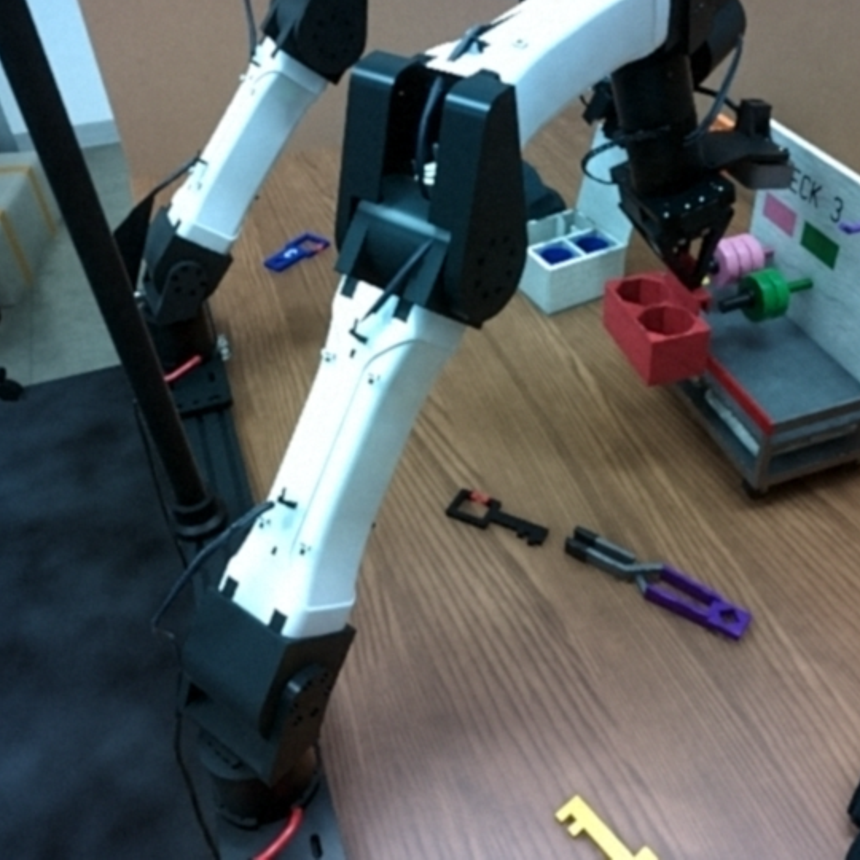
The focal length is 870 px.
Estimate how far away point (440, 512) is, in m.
0.782
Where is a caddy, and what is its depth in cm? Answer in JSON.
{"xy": [668, 341], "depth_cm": 72.7}
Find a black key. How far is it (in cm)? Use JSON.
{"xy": [453, 512], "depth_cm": 77.2}
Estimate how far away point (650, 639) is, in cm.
67.7
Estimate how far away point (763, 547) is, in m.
0.748
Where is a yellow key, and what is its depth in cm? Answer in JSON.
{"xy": [578, 809], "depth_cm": 56.9}
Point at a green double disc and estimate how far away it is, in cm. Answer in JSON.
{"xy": [760, 282], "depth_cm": 79.2}
